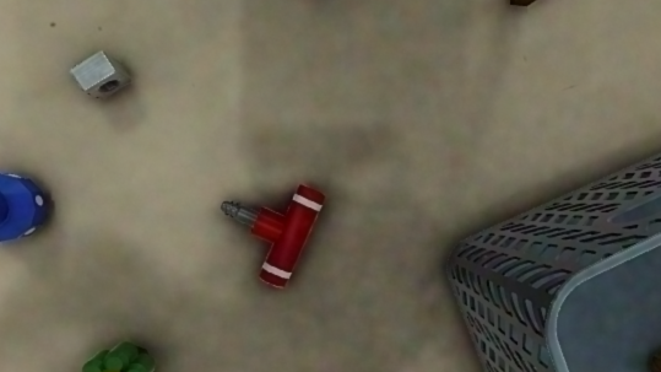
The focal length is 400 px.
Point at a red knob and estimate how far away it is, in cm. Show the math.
Location: (287, 232)
Edge pixels: (221, 205), (305, 242)
Span in the image = √((305 - 221)² + (242 - 205)²) = 92 px
Actual span ≈ 5.5 cm
Distance from the camera = focal length × actual span / span in the image = 400 × 5.5 / 92 = 23.9 cm
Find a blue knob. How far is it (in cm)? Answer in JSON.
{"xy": [6, 210], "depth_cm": 21.9}
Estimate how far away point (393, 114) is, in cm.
26.2
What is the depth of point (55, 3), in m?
0.236
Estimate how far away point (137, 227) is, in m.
0.252
